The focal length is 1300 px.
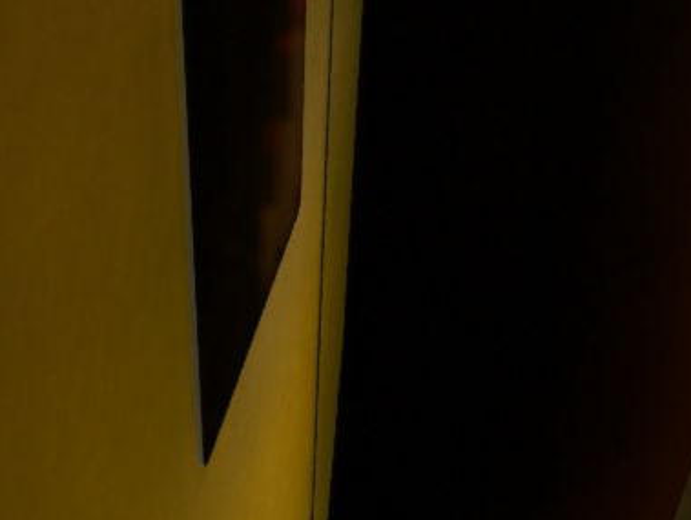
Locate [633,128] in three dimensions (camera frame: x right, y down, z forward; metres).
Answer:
(0.074, -0.034, 0.334)

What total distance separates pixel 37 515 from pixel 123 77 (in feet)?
0.165

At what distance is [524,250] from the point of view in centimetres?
36.9

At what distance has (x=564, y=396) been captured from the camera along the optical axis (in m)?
0.405

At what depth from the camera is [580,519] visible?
1.453 ft

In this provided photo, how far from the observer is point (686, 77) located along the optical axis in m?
0.320

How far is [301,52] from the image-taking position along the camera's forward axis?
250 millimetres

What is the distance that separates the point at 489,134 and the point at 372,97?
0.032 meters

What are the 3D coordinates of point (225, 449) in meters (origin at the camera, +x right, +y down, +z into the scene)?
(-0.023, 0.036, 0.248)

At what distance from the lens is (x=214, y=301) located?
21.1 cm

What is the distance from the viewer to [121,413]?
6.76 inches

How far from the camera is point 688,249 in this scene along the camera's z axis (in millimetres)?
356

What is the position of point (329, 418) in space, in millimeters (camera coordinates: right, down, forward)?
(-5, 50, 409)

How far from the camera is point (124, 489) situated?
0.180 m
